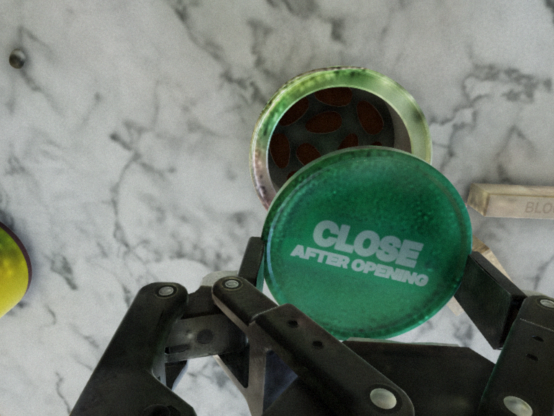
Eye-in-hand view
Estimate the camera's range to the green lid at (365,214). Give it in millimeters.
147 millimetres

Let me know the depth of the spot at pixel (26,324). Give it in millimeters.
291 millimetres

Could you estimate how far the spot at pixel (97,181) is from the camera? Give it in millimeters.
251 millimetres

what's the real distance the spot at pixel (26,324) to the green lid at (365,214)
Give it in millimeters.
281 millimetres

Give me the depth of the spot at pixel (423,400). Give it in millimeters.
79 millimetres

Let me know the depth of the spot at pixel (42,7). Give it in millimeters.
218 millimetres

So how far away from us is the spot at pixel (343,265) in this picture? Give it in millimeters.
155 millimetres

